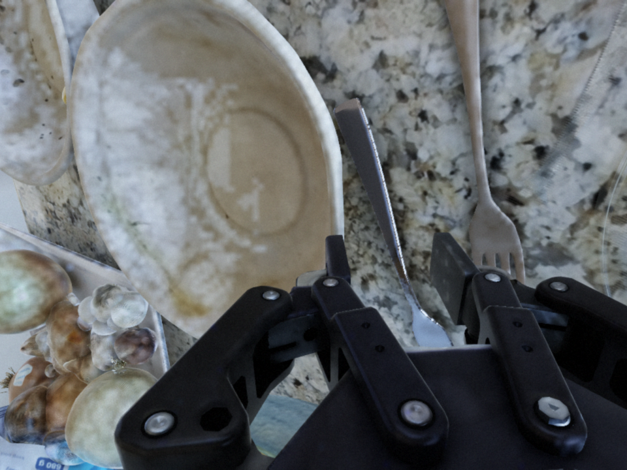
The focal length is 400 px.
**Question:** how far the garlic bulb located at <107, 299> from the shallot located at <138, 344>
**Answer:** About 6.2 cm apart.

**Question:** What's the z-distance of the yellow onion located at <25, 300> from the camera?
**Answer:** The yellow onion located at <25, 300> sits about 41.5 cm away.

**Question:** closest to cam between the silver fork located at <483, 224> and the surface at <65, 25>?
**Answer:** The silver fork located at <483, 224>, by the look of it.

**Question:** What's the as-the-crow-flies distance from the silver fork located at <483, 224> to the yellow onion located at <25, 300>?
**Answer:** ~43.6 cm

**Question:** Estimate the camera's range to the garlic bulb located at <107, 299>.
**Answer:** It's roughly 35.3 cm from the lens.

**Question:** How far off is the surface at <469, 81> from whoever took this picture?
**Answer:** I'd estimate 17.7 cm.

